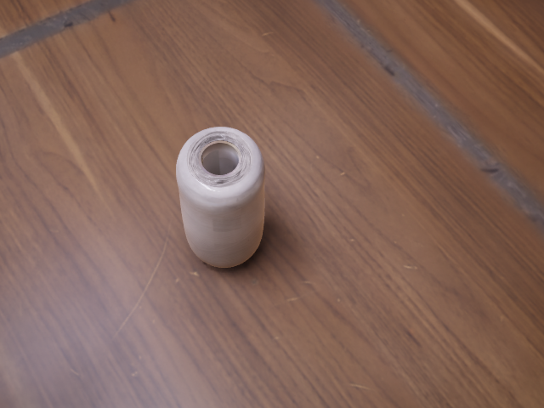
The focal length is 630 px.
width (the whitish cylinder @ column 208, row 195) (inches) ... 1.9
